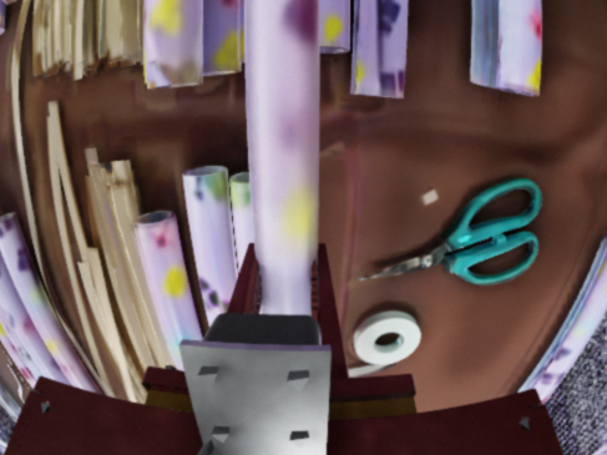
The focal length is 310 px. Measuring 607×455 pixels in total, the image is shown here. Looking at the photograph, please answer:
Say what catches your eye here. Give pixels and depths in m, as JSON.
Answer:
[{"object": "purple roll", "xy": [384, 57], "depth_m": 0.137}, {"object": "beige strip", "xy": [33, 220], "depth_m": 0.202}, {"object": "teal scissors", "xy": [481, 252], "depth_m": 0.205}]

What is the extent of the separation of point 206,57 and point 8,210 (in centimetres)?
24.6

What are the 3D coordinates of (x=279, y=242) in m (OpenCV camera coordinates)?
(-0.010, 0.006, 0.127)

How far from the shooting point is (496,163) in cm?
19.5

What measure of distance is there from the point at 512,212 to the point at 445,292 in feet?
0.275

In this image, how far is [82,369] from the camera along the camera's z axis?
10.54 inches

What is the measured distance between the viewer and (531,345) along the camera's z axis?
0.880 ft

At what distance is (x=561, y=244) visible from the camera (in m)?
0.216

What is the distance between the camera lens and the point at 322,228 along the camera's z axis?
0.209m

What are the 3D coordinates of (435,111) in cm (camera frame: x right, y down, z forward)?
(8.3, -7.3, 17.7)

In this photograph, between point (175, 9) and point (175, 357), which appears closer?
point (175, 9)

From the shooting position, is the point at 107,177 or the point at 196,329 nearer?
the point at 107,177

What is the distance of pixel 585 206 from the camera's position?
0.658ft

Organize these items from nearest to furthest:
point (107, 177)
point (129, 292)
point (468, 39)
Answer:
point (468, 39)
point (107, 177)
point (129, 292)

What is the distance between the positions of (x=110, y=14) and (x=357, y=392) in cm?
23.5

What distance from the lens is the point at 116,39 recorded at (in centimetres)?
14.7

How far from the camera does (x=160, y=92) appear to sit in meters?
0.171

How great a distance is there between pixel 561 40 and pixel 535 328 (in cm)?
27.5
